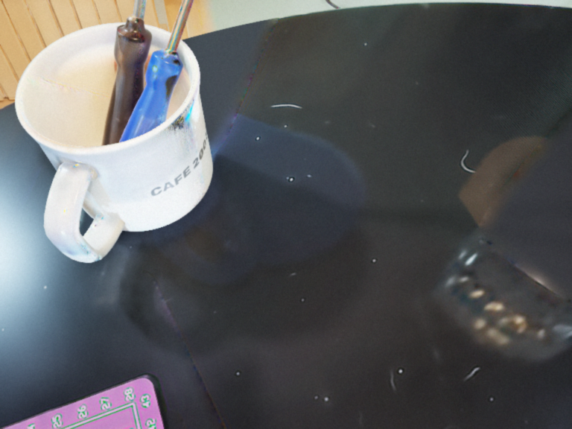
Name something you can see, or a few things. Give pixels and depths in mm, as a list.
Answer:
- mug (175, 182): 250 mm
- blue screwdriver (157, 104): 252 mm

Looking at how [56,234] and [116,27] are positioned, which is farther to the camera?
[116,27]

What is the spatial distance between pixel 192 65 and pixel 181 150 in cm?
3.7

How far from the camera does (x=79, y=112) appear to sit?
276 millimetres

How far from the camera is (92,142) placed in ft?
0.964

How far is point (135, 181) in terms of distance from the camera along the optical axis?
0.774 ft

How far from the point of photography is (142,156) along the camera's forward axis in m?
0.226

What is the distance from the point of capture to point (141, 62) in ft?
0.826

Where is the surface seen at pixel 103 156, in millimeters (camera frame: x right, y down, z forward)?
(-72, -23, 217)

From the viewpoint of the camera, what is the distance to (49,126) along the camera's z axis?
0.254 m

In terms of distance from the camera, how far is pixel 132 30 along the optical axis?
243 mm

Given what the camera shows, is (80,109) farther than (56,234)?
Yes

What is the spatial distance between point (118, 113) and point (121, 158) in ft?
0.173

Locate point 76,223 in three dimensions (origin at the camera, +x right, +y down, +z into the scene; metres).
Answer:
(-0.084, 0.003, 0.221)

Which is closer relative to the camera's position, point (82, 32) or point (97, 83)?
point (82, 32)

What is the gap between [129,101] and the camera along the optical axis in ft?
0.860

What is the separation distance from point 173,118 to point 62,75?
0.073m

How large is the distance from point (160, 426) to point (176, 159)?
0.111 metres
